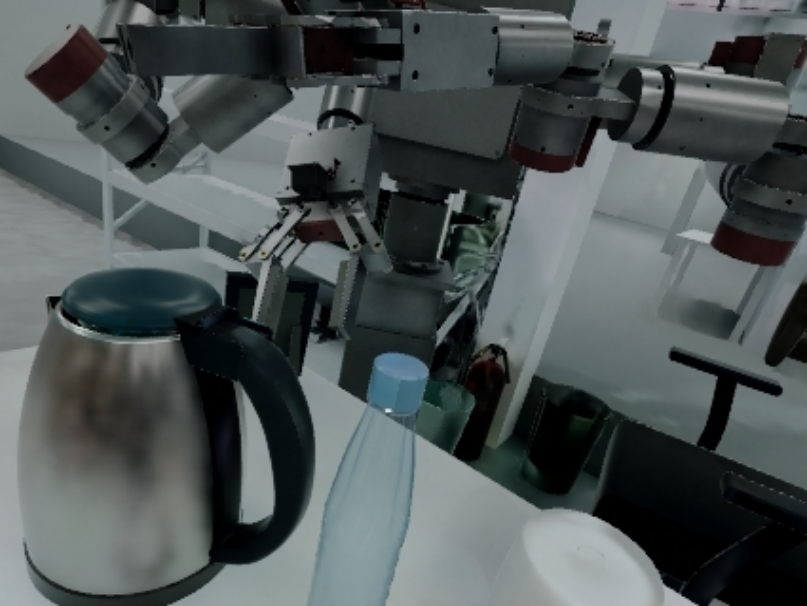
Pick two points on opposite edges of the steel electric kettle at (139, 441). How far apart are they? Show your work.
Physical span ≈ 18.4 cm
Opposite edges: (17, 441), (314, 441)
Span in the image = 314 - 17 = 297 px
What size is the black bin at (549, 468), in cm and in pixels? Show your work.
Physical span ≈ 41.8 cm
Opposite edges: (551, 493), (580, 389)
Span in the image = √((580 - 551)² + (493 - 389)²) = 108 px
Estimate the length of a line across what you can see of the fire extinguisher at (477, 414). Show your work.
Physical span ≈ 49.4 cm
Opposite edges: (465, 459), (499, 340)
Span in the image = √((499 - 465)² + (459 - 340)²) = 124 px
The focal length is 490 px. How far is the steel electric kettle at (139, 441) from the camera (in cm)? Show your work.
Depth = focal length · physical span / span in the image = 490 · 18.4 / 297 = 30.4 cm
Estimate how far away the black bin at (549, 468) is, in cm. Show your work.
Depth = focal length · physical span / span in the image = 490 · 41.8 / 108 = 189.6 cm
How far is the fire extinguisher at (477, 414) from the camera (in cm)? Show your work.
Depth = focal length · physical span / span in the image = 490 · 49.4 / 124 = 195.2 cm
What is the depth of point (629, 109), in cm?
44.0
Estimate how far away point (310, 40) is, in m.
0.297
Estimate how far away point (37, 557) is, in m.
0.335
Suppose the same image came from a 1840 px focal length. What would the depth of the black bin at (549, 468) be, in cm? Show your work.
Depth = focal length · physical span / span in the image = 1840 · 41.8 / 108 = 712.1 cm
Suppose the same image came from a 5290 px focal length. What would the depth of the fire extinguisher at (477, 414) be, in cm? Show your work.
Depth = focal length · physical span / span in the image = 5290 · 49.4 / 124 = 2107.5 cm
